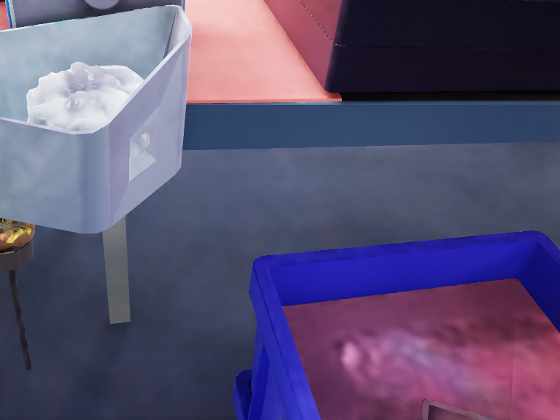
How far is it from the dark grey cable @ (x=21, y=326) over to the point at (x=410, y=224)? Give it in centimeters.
113.0cm

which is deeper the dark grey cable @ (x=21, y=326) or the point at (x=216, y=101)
the dark grey cable @ (x=21, y=326)

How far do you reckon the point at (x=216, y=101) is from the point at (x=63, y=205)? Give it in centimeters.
14.7cm

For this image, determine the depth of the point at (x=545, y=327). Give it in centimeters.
73.6cm

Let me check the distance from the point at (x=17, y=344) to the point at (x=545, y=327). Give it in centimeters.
92.1cm

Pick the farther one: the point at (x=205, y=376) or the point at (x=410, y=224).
the point at (x=410, y=224)

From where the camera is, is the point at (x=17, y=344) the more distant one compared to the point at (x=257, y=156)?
no

